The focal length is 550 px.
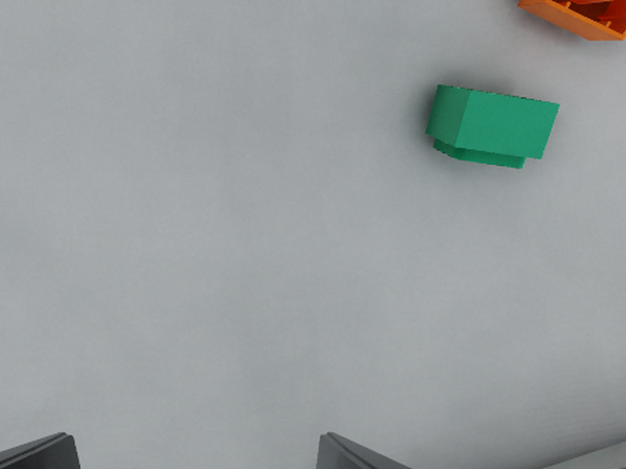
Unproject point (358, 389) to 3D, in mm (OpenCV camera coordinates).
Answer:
(21, 75, 270)

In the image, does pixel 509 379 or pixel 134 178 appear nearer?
pixel 134 178

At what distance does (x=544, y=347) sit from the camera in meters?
0.275

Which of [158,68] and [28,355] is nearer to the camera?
[158,68]

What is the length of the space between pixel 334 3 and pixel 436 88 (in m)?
0.052

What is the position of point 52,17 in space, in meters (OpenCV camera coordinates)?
(-0.098, -0.082, 0.200)

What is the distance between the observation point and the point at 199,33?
0.687 ft

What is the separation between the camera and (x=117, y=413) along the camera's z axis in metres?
0.258

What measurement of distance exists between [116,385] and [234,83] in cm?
15.0

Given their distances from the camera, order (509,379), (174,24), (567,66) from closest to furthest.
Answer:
(174,24), (567,66), (509,379)

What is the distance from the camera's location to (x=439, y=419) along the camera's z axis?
0.925 ft

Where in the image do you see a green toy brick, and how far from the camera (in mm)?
[487,130], 204 mm

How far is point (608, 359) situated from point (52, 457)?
26.7 cm

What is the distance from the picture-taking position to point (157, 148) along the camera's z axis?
22.1 cm

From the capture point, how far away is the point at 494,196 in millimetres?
247

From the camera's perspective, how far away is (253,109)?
221 mm

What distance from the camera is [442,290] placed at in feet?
0.849

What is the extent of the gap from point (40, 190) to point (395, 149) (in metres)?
0.148
